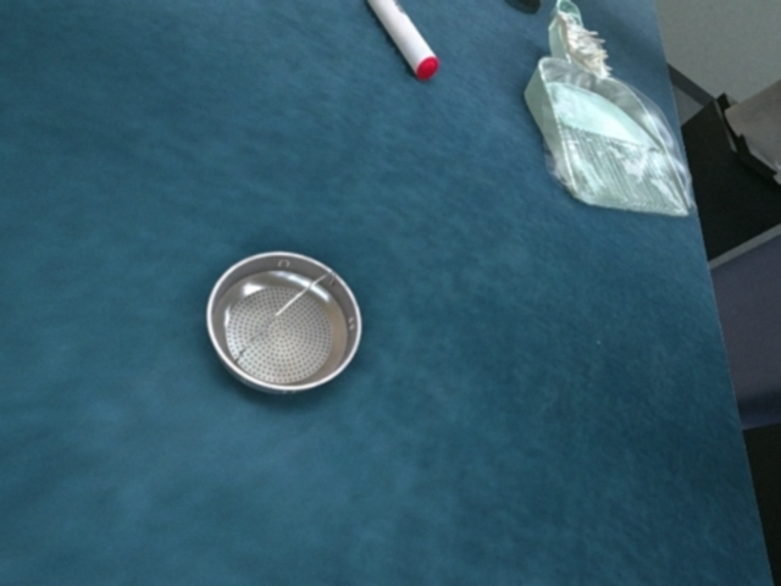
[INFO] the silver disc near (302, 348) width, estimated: 5.1 cm
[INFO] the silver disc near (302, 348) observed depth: 14.7 cm
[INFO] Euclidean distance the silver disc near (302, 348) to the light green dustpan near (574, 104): 27.7 cm
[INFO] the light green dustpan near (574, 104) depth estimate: 29.9 cm
